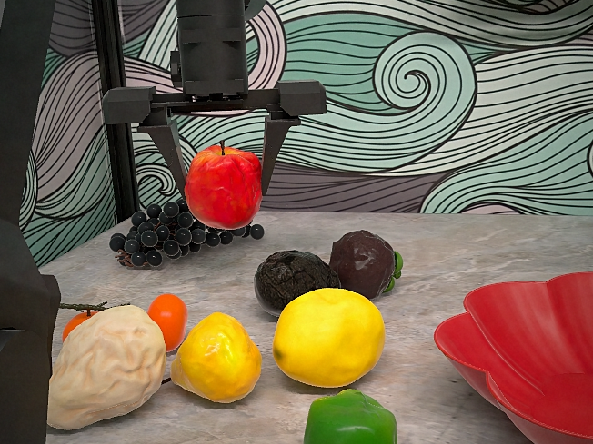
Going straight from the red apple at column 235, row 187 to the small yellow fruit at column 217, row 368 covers 200 millimetres.
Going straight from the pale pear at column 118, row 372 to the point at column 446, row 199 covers 643 millimetres.
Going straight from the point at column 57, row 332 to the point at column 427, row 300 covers 325 millimetres.
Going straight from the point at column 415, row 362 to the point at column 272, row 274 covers 135 millimetres.
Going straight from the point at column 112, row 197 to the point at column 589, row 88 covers 696 millimetres.
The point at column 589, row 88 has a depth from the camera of 877 millimetres.
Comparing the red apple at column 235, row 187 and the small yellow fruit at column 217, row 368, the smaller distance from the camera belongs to the small yellow fruit.
